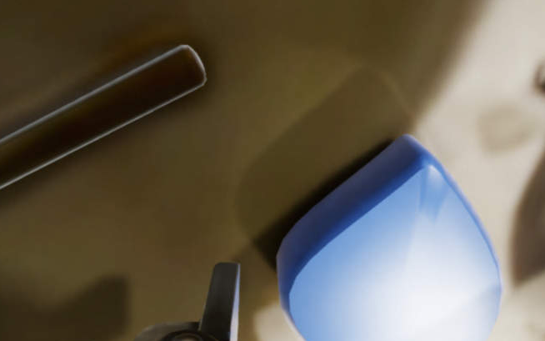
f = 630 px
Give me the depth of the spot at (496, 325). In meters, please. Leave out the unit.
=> 0.22
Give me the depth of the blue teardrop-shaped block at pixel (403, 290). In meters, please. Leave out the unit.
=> 0.17
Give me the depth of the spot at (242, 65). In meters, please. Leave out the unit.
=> 0.19
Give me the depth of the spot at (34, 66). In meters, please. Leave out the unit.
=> 0.19
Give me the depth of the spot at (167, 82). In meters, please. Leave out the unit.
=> 0.18
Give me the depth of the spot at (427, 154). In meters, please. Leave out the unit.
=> 0.17
